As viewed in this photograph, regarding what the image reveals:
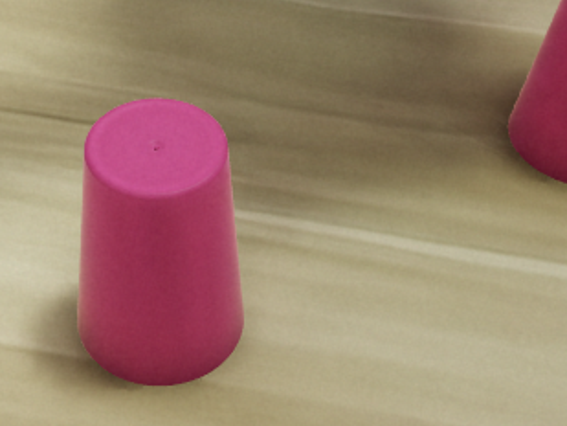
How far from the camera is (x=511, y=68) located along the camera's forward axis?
19.47 inches

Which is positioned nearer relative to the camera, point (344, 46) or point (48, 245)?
point (48, 245)

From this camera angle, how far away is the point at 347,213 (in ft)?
1.407

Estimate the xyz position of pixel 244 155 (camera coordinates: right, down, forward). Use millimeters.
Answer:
(-16, -24, 447)

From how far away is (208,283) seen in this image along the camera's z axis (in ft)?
1.131

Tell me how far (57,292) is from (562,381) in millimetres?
179

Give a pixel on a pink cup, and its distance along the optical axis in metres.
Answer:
(189, 302), 0.345 metres

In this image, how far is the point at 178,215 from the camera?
12.54 inches

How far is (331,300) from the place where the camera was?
1.310 ft

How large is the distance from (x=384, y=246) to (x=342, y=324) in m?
0.041

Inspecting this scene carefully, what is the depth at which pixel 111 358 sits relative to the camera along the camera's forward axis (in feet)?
1.197

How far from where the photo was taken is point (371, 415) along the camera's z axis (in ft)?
1.206

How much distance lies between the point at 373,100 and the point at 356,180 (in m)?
0.050

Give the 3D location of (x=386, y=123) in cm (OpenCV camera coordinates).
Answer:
(4.3, -3.7, 46.5)

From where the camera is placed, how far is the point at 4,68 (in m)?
0.474

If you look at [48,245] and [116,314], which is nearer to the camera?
[116,314]

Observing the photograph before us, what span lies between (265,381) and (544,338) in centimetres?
10.1
